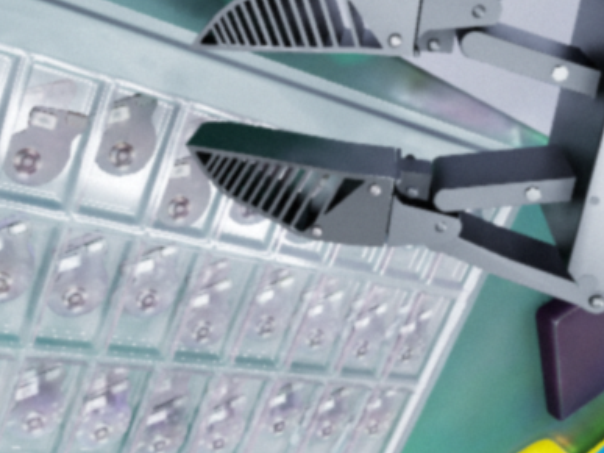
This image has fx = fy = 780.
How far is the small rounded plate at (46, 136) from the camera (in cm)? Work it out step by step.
Real span ~ 2.6 cm
Endpoints: (21, 184), (61, 109)
Span in the image = sqrt((61 - 21)**2 + (184 - 109)**2) = 85 px
Depth = focal length * real span / span in the image = 780 * 2.6 / 85 = 23.9 cm
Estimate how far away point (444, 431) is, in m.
0.389
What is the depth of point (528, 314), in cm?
38.2
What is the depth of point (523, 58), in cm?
20.0
